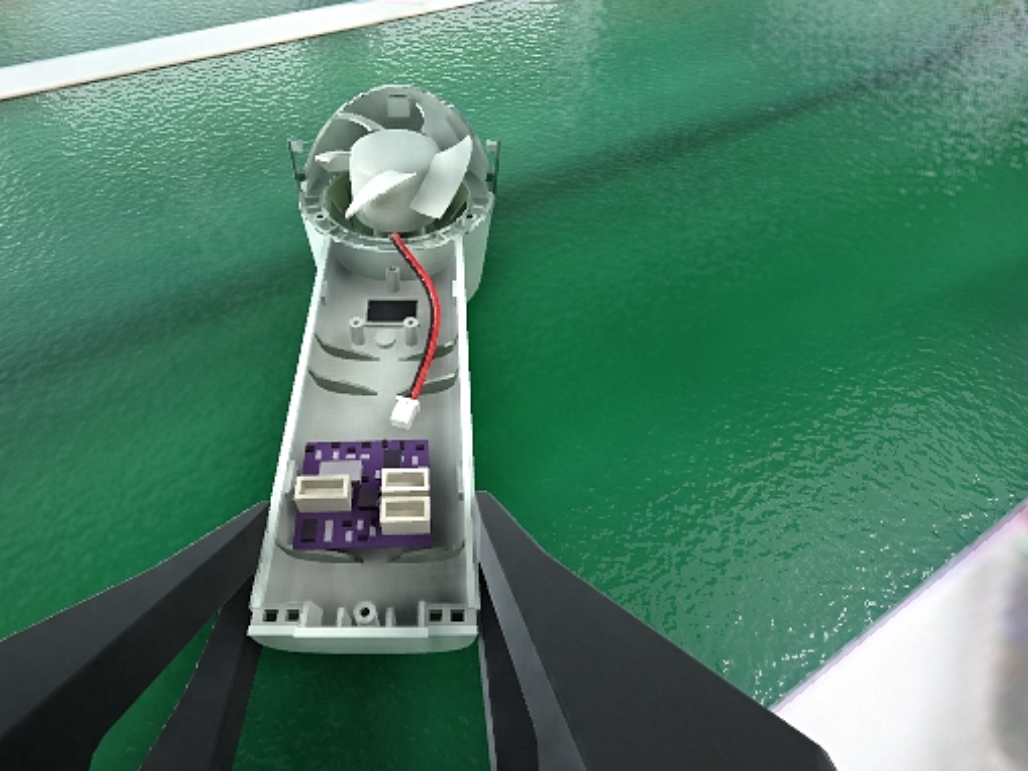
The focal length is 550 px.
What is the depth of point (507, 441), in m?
0.164
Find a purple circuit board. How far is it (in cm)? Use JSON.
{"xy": [358, 493], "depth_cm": 11.9}
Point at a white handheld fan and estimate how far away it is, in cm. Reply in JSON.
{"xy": [376, 380], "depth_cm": 14.9}
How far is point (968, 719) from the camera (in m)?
0.119
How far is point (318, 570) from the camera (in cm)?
11.6
